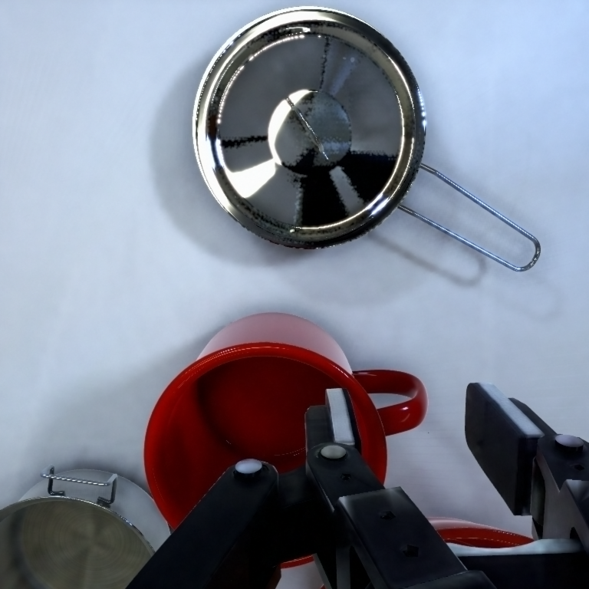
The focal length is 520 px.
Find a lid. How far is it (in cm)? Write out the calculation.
Position in the image: (342, 123)
Endpoints: (310, 9), (310, 249)
Size in pixels = 249 - 9 = 240 px
Actual size: about 9.9 cm
Distance from the camera = focal length * actual size / size in pixels = 520 * 9.9 / 240 = 21.4 cm
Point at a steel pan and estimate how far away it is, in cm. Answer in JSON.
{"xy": [485, 206], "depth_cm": 23.1}
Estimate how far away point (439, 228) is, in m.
0.233
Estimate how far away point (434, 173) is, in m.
0.229
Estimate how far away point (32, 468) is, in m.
0.282
